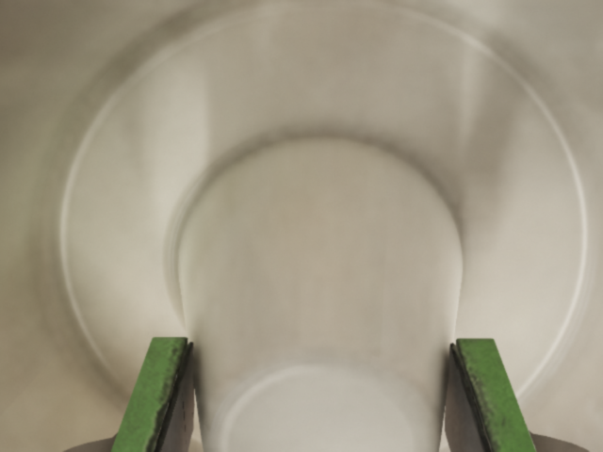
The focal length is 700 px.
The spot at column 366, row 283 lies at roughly 5.0 inches from the camera.
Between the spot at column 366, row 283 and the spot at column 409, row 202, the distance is 1.4 inches.
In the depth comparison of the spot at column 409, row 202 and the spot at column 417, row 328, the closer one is the spot at column 417, row 328.
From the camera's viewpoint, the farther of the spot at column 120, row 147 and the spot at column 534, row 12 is the spot at column 120, row 147.
